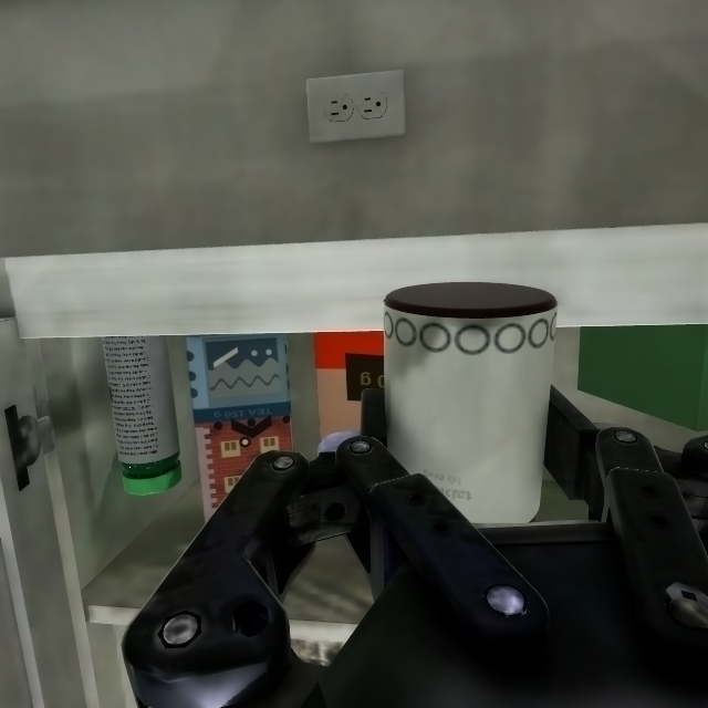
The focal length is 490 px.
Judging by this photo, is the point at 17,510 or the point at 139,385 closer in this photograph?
the point at 17,510

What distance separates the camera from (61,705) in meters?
0.369

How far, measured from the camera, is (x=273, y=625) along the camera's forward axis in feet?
0.241

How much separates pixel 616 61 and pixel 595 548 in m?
0.603

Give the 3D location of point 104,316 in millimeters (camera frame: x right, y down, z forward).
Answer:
(-171, -25, 334)

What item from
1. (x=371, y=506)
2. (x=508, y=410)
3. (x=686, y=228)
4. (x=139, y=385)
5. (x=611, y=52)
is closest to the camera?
(x=371, y=506)

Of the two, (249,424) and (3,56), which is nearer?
(249,424)

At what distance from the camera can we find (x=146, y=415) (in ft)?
1.439

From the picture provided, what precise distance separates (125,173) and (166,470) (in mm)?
396

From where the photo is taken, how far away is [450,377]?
0.127 meters

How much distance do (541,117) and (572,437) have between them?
51.9cm

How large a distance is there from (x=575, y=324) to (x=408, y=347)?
0.197 metres

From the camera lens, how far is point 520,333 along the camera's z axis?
12.3cm

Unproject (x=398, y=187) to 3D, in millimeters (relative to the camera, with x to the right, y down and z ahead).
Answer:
(53, -198, 578)

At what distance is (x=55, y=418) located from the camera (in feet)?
1.339

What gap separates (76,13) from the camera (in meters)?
0.594

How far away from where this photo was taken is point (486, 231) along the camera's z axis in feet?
1.879

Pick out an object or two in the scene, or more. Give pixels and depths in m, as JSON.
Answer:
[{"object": "bottle", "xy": [136, 437], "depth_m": 0.440}]
